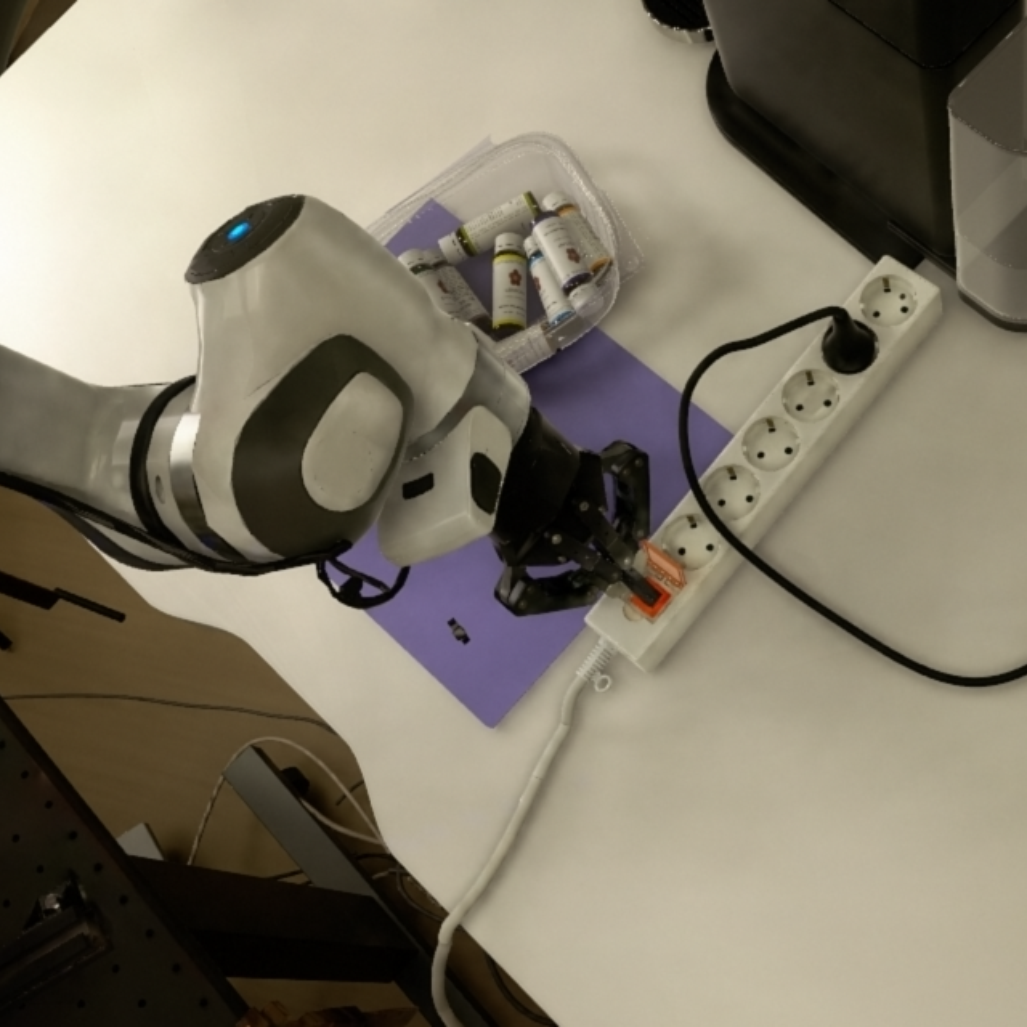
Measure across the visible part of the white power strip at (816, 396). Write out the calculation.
True size ≈ 5.8 cm
Endpoints: (787, 372), (852, 425)
Size in pixels = √((852 − 787)² + (425 − 372)²) = 84 px
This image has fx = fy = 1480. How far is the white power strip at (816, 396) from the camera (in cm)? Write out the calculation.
Distance from the camera = focal length × true size ÷ size in pixels = 1480 × 5.8 ÷ 84 = 102.2 cm
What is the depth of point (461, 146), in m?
1.141
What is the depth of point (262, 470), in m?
0.677
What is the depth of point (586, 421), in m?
1.047
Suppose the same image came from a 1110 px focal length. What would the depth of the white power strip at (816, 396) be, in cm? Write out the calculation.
Distance from the camera = focal length × true size ÷ size in pixels = 1110 × 5.8 ÷ 84 = 76.6 cm
